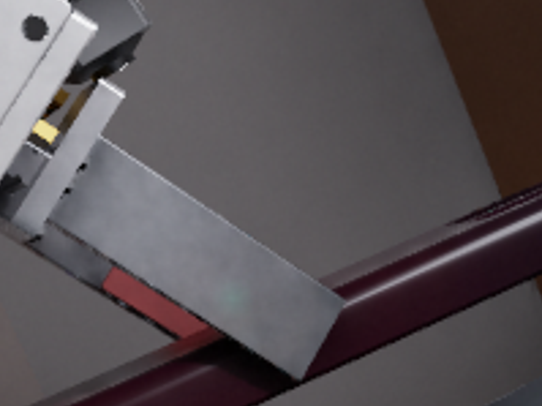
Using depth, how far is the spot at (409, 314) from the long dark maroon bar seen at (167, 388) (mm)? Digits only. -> 64
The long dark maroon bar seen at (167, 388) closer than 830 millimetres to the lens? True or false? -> True
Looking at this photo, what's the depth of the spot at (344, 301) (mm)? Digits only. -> 397
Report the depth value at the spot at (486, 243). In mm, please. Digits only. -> 416
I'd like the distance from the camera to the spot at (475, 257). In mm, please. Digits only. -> 415
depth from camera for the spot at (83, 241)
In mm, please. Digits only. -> 376
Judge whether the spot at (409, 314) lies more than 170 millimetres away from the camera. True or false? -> True
